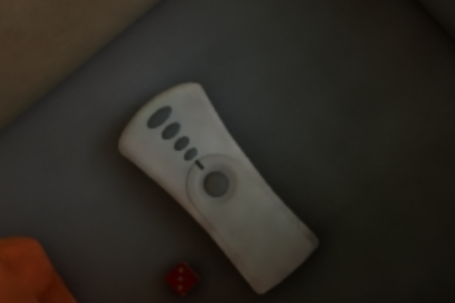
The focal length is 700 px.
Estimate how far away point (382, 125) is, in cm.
44.1
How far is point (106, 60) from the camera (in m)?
0.444
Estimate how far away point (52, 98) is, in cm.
44.1
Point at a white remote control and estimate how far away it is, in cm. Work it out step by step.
Position in the image: (186, 149)
Edge pixels: (146, 104), (300, 264)
Size in the image = √((300 − 146)² + (264 − 104)²) = 222 px
True size ≈ 13.0 cm
Depth = focal length × true size / size in the image = 700 × 13.0 / 222 = 41.0 cm
